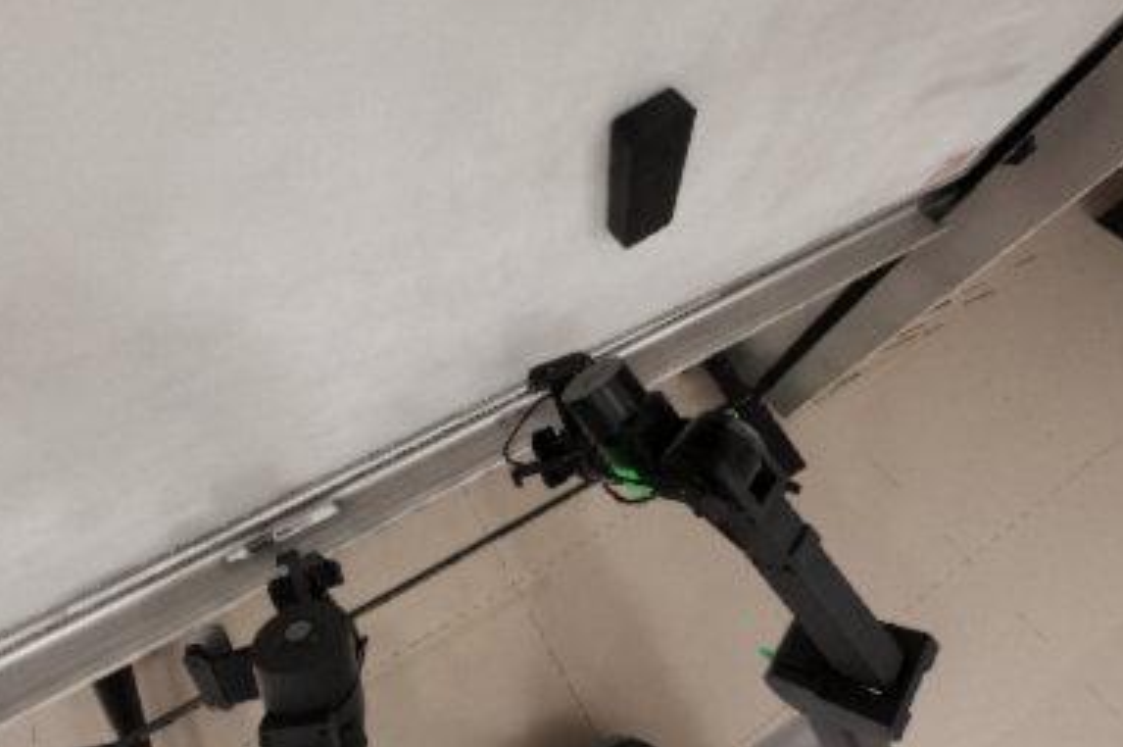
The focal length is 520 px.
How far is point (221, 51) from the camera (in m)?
0.207
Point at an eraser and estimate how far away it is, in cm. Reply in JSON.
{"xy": [636, 142], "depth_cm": 33.7}
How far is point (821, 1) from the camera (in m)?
0.362
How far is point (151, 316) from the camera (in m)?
0.293
